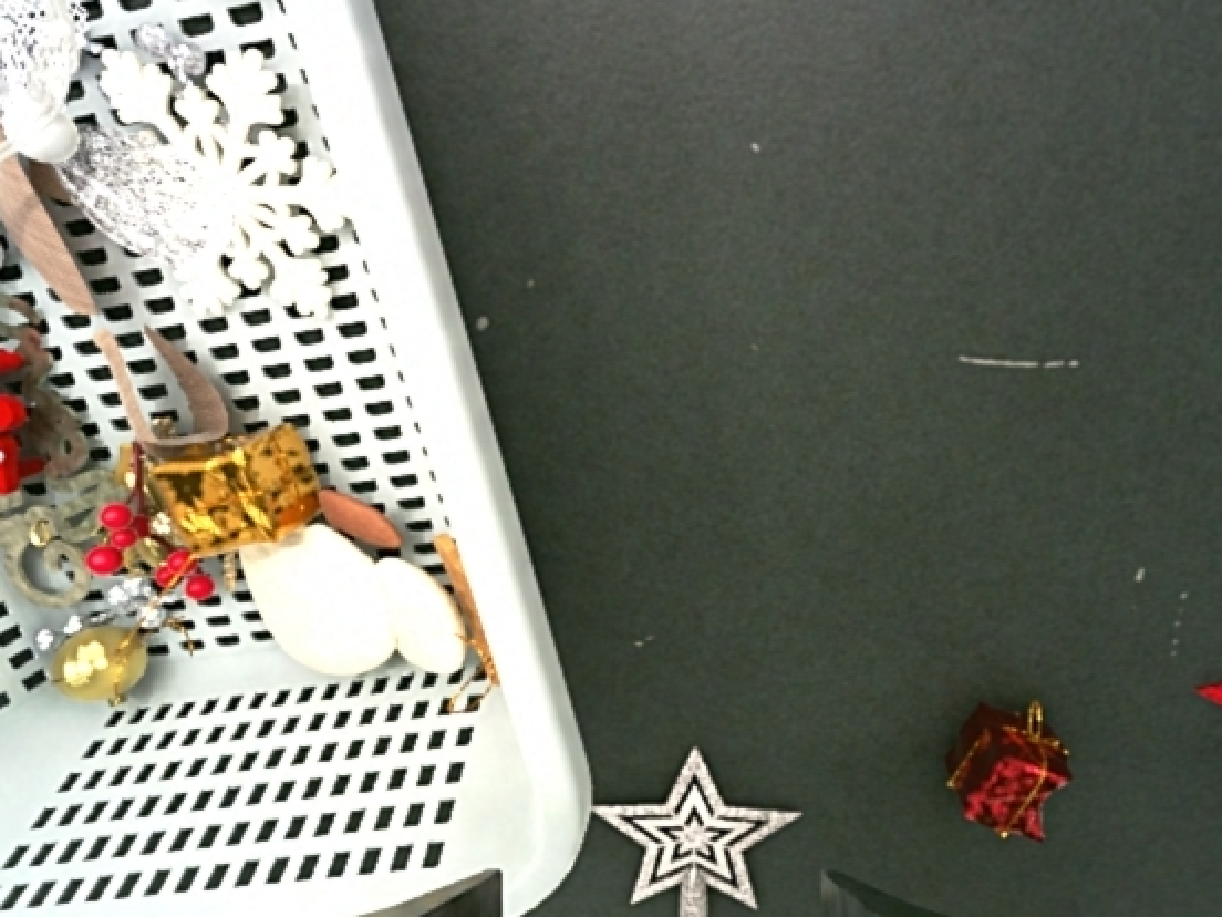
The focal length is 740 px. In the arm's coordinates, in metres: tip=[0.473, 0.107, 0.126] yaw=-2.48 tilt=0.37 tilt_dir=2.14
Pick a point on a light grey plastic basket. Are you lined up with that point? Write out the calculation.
Light grey plastic basket: at (492, 827)
Spot straight below the gripper: (687, 528)
Error right in the image: about -0.058 m
Error up in the image: about -0.064 m
Image right, in the arm's axes = (cos(yaw), sin(yaw)) = (cos(-2.48), sin(-2.48)) = (-0.789, -0.614)
Image up, in the arm's axes = (-sin(yaw), cos(yaw)) = (0.614, -0.789)
Move = error right * image right + error up * image up = -0.058 * (-0.789, -0.614) + (-0.064) * (0.614, -0.789) = (0.006, 0.086) m
New position = tip + move = (0.473, 0.107) + (0.006, 0.086) = (0.479, 0.193) m
Length of the move = sqrt(0.006^2 + 0.086^2) = 0.086 m
Lined up (within 0.02 m)? 0.086 >= 0.02, so no
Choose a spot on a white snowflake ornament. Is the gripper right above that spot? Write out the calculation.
White snowflake ornament: at (315, 198)
Spot straight below the gripper: (687, 528)
Error right in the image: about -0.116 m
Error up in the image: about 0.118 m
Image right, in the arm's axes = (cos(yaw), sin(yaw)) = (cos(-2.48), sin(-2.48)) = (-0.789, -0.614)
Image up, in the arm's axes = (-sin(yaw), cos(yaw)) = (0.614, -0.789)
Move = error right * image right + error up * image up = -0.116 * (-0.789, -0.614) + 0.118 * (0.614, -0.789) = (0.164, -0.022) m
New position = tip + move = (0.473, 0.107) + (0.164, -0.022) = (0.637, 0.085) m
Length of the move = sqrt(0.164^2 + (-0.022)^2) = 0.165 m
Lined up (within 0.02 m)? 0.165 >= 0.02, so no
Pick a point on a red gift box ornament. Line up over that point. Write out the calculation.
Red gift box ornament: at (1019, 771)
Spot straight below the gripper: (687, 528)
Error right in the image: about 0.126 m
Error up in the image: about -0.081 m
Image right, in the arm's axes = (cos(yaw), sin(yaw)) = (cos(-2.48), sin(-2.48)) = (-0.789, -0.614)
Image up, in the arm's axes = (-sin(yaw), cos(yaw)) = (0.614, -0.789)
Move = error right * image right + error up * image up = 0.126 * (-0.789, -0.614) + (-0.081) * (0.614, -0.789) = (-0.149, -0.013) m
New position = tip + move = (0.473, 0.107) + (-0.149, -0.013) = (0.324, 0.094) m
Length of the move = sqrt((-0.149)^2 + (-0.013)^2) = 0.150 m
Lined up to begin with (within 0.02 m)? 0.150 >= 0.02, so no
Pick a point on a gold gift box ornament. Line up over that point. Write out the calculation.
Gold gift box ornament: at (220, 501)
Spot straight below the gripper: (687, 528)
Error right in the image: about -0.152 m
Error up in the image: about 0.026 m
Image right, in the arm's axes = (cos(yaw), sin(yaw)) = (cos(-2.48), sin(-2.48)) = (-0.789, -0.614)
Image up, in the arm's axes = (-sin(yaw), cos(yaw)) = (0.614, -0.789)
Move = error right * image right + error up * image up = -0.152 * (-0.789, -0.614) + 0.026 * (0.614, -0.789) = (0.136, 0.073) m
New position = tip + move = (0.473, 0.107) + (0.136, 0.073) = (0.609, 0.180) m
Length of the move = sqrt(0.136^2 + 0.073^2) = 0.154 m
Lined up to begin with (within 0.02 m)? 0.154 >= 0.02, so no
